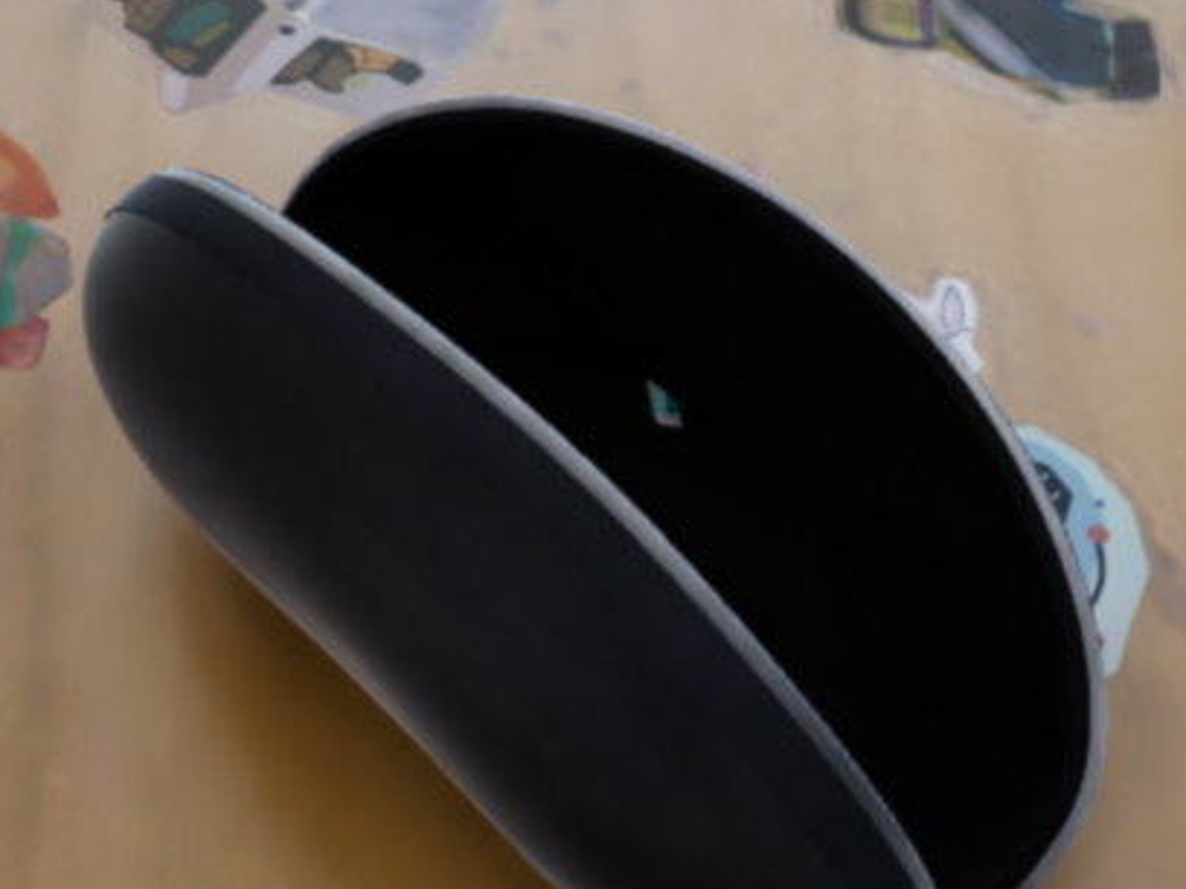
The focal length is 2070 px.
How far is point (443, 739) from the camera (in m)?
0.257
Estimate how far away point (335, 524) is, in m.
0.249
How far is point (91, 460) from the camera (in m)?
0.331
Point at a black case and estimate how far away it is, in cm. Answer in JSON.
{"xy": [675, 658], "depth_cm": 23.9}
